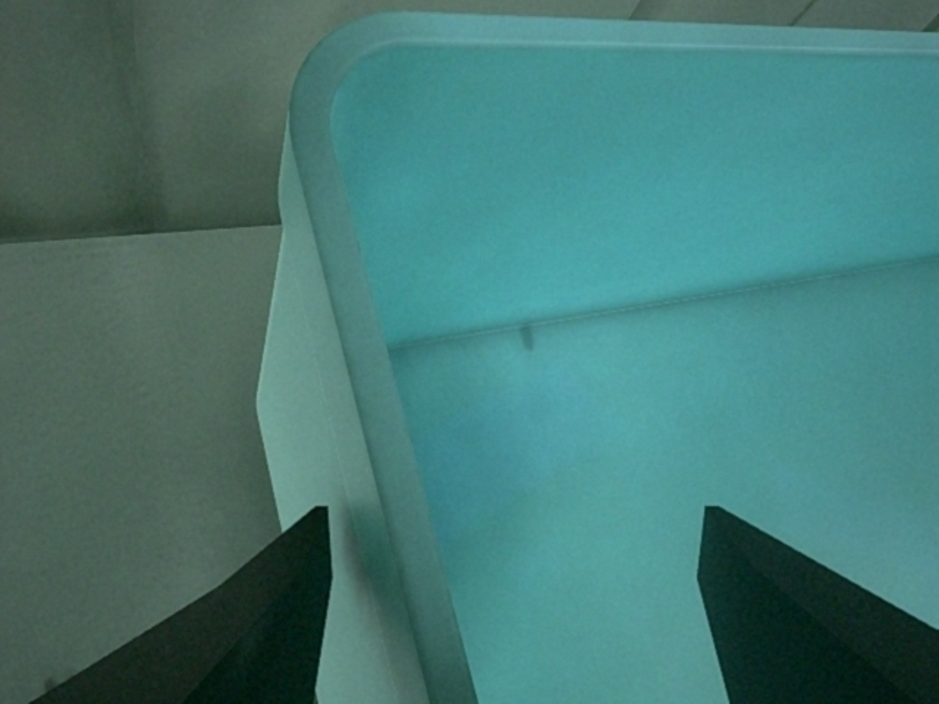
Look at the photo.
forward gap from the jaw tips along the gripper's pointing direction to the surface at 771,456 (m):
0.107
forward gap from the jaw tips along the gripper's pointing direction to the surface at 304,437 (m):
0.016
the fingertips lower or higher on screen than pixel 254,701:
higher
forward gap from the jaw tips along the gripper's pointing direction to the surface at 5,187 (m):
0.105
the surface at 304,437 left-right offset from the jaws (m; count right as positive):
-0.027
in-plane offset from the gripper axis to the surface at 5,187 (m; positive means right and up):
(-0.113, 0.027)
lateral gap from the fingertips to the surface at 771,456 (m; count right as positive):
0.075
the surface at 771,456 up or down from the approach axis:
down
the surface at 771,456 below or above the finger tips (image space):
above
